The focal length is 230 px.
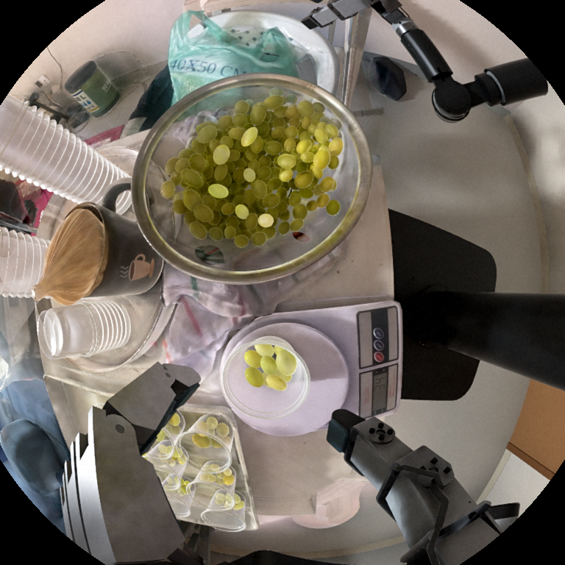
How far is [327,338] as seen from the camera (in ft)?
0.790

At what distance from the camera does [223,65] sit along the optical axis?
330 millimetres

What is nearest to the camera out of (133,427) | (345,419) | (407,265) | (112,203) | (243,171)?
(133,427)

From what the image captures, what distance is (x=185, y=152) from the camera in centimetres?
23.2

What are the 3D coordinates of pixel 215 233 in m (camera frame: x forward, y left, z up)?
(0.246, 0.075, 0.055)

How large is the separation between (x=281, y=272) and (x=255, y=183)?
0.125 meters

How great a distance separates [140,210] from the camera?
0.667 feet

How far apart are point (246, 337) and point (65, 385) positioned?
441 millimetres

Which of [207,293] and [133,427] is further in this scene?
[207,293]

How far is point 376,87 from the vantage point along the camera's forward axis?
3.340 feet

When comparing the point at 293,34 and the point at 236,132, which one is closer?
the point at 236,132

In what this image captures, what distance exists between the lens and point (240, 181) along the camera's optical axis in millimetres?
264

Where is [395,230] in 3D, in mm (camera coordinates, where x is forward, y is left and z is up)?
(612, -334, 153)

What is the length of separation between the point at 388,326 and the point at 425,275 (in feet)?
1.529

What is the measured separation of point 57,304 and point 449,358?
1.067 metres

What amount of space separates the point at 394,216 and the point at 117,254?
0.679 metres

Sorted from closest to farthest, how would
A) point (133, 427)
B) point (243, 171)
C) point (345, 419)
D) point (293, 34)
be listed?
1. point (133, 427)
2. point (345, 419)
3. point (243, 171)
4. point (293, 34)

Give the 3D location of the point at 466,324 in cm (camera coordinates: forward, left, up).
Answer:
(37.3, -39.2, -9.0)

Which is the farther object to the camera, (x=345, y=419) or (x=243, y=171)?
(x=243, y=171)

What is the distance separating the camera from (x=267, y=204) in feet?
0.822

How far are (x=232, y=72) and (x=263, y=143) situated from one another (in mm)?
313

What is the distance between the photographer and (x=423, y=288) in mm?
607

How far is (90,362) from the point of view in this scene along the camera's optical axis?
282 millimetres
